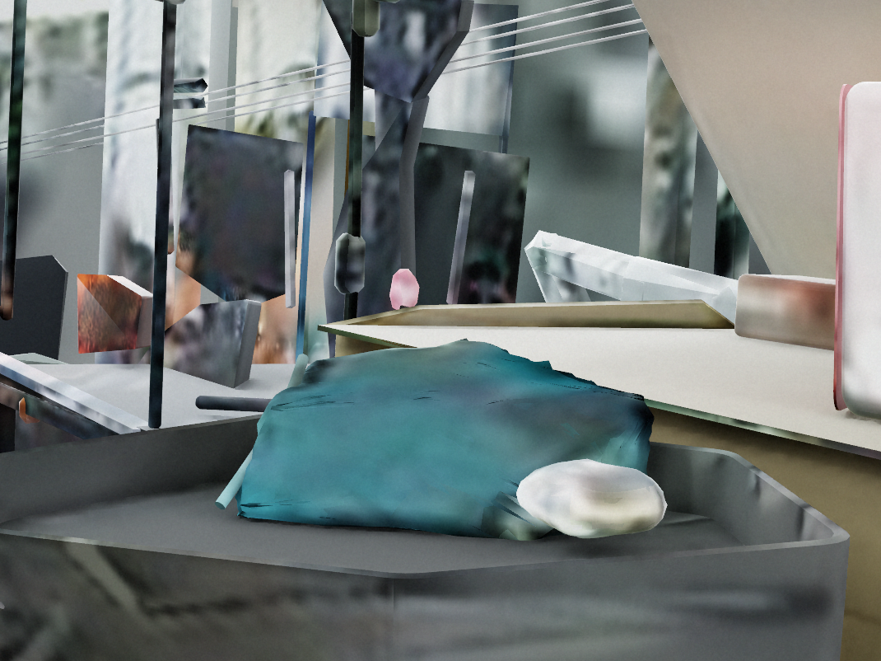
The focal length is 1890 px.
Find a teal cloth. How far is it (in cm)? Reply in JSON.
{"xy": [452, 422], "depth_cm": 92.7}
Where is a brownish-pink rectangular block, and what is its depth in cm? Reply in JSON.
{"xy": [813, 311], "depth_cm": 146.1}
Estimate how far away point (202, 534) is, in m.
0.88
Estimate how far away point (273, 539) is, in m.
0.88
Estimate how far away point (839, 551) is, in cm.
76.2
